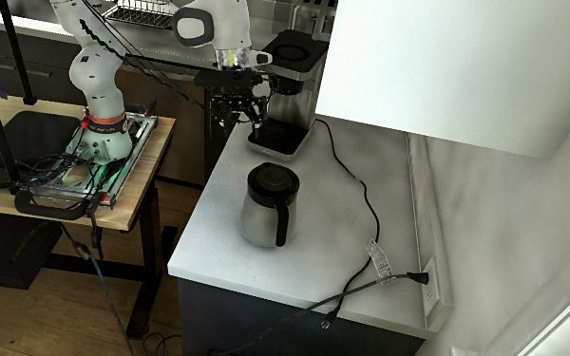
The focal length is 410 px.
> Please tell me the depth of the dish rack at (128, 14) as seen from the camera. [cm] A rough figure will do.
210
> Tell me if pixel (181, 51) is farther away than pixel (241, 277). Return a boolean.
True
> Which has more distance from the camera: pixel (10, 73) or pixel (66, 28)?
pixel (10, 73)
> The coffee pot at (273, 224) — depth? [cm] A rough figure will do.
104
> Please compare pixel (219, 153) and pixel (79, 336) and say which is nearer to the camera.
pixel (79, 336)
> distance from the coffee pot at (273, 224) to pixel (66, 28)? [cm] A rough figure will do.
78
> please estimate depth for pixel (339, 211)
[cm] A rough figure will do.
124
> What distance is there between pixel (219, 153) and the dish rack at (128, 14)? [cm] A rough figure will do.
87
